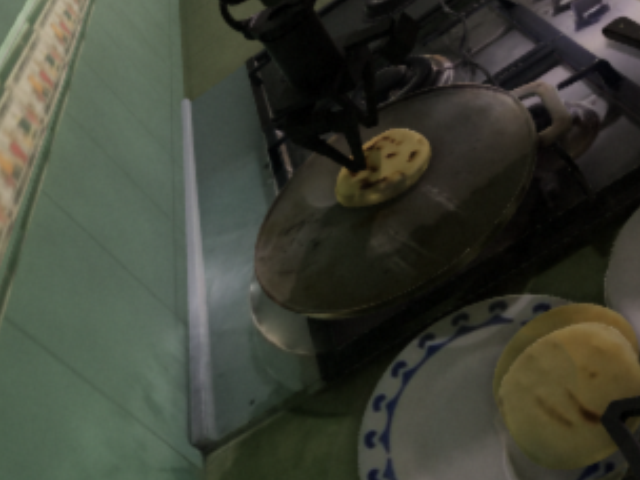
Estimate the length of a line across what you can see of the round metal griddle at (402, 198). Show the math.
Actual size: about 34.0 cm
Endpoints: (267, 294), (557, 91)
Size in the image = sqrt((557 - 267)^2 + (294 - 91)^2) = 354 px
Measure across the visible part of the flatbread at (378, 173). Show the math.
Actual size: about 10.4 cm
Endpoints: (346, 206), (418, 133)
Size in the image = sqrt((418 - 346)^2 + (206 - 133)^2) = 103 px
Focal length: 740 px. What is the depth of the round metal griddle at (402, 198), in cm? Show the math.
Depth = focal length * actual size / size in the image = 740 * 34.0 / 354 = 71.1 cm
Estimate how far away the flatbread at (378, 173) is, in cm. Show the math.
Depth = focal length * actual size / size in the image = 740 * 10.4 / 103 = 74.7 cm
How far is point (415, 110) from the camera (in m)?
0.826
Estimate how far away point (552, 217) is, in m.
0.660
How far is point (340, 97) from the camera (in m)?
0.771
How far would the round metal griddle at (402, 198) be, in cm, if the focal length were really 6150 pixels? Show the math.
Depth = focal length * actual size / size in the image = 6150 * 34.0 / 354 = 590.7 cm
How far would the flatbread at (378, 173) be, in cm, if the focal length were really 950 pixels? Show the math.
Depth = focal length * actual size / size in the image = 950 * 10.4 / 103 = 95.9 cm
